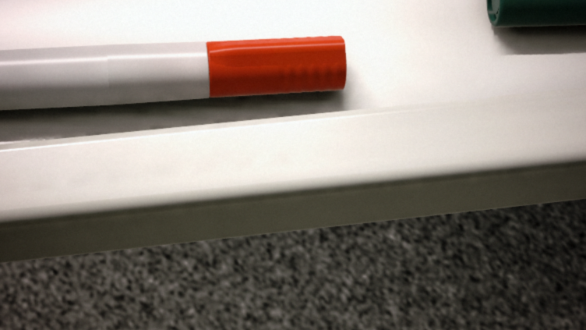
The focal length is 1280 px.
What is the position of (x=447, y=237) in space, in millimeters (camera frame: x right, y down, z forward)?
(137, 64, 1127)

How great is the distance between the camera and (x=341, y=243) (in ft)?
3.67

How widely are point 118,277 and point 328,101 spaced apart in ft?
2.35

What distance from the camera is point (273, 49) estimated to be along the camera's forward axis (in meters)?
0.38

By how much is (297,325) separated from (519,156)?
73.1 cm

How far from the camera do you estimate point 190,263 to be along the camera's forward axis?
3.601 feet

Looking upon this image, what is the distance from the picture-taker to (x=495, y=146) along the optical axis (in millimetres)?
360

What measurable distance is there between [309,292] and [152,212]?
0.75m

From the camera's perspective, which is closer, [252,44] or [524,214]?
[252,44]

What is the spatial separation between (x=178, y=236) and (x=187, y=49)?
0.191ft

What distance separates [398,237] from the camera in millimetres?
1124

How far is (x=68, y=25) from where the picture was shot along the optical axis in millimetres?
402

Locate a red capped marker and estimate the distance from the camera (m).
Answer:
(22,75), 0.373 m

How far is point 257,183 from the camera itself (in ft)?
1.14

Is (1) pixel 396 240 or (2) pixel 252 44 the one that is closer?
(2) pixel 252 44

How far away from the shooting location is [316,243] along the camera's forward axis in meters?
1.11

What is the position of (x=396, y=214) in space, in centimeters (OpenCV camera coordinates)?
(3.0, 1.4, 37.2)

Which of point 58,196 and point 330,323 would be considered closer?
point 58,196
